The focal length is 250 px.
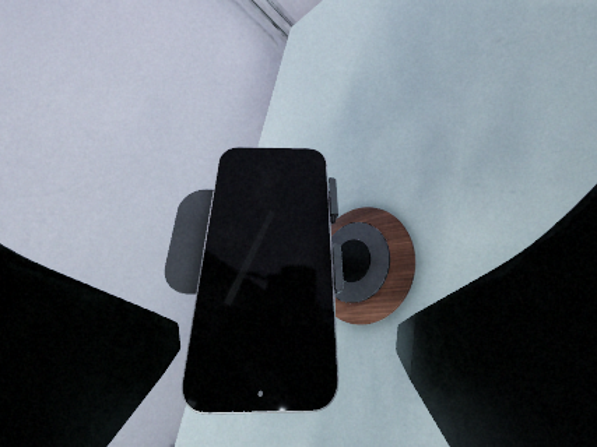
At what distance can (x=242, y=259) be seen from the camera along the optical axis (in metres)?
0.14

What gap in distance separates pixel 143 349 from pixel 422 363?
0.281 ft

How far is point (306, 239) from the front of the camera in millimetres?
143

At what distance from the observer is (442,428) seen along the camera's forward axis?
0.07m

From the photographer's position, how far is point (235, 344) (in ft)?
0.40

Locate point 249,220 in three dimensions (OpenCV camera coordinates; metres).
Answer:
(-0.028, -0.002, 0.148)

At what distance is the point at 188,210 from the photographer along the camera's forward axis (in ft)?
0.53

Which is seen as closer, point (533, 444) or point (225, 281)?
point (533, 444)

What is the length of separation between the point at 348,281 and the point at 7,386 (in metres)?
0.20

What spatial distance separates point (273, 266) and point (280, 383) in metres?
0.05

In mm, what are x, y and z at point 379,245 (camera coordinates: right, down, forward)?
(60, 16, 187)

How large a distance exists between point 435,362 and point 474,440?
0.057ft

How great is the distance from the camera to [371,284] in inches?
7.18

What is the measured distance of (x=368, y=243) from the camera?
194 millimetres

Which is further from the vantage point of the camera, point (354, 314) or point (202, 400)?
point (354, 314)

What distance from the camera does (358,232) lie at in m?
0.20

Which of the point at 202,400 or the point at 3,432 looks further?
the point at 202,400
